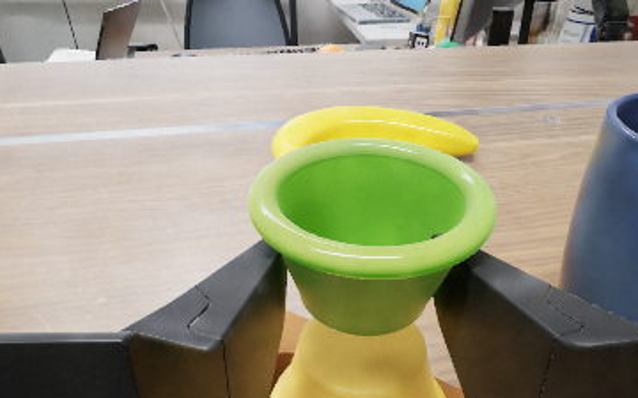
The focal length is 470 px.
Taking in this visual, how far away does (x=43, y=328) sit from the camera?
226mm

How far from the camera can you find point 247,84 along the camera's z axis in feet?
1.82

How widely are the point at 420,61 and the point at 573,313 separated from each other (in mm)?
616

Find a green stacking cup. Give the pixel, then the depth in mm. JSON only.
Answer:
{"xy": [350, 191], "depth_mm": 120}

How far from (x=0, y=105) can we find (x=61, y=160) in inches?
6.96

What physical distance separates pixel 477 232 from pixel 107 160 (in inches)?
14.26

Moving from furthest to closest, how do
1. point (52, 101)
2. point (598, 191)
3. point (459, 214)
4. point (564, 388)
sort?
point (52, 101), point (598, 191), point (459, 214), point (564, 388)

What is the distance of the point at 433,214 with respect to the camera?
11.1 centimetres

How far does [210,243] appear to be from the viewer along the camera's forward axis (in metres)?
0.28

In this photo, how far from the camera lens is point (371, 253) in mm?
78

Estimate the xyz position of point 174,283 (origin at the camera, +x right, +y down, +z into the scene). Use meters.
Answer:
(-0.077, 0.046, 0.252)

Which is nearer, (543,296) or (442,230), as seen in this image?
(543,296)

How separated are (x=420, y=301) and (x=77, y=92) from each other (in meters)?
0.54

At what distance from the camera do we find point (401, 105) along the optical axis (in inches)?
19.28

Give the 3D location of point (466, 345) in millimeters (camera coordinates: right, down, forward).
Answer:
(29, 28, 87)

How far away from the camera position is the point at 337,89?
1.761ft

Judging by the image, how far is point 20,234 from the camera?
0.29 meters

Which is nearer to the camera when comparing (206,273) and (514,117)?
(206,273)
